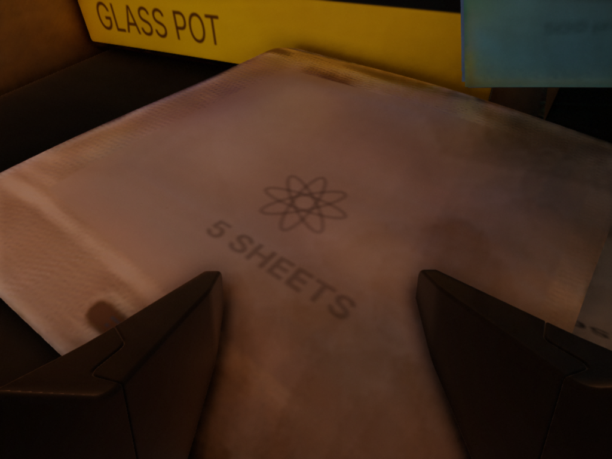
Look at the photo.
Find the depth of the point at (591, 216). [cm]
14.3 cm
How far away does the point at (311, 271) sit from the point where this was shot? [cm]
11.5 cm
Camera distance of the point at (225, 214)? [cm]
13.1 cm
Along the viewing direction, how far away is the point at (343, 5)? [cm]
22.0 cm
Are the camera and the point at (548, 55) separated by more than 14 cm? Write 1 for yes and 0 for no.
0
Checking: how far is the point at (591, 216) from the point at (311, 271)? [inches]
3.9 in
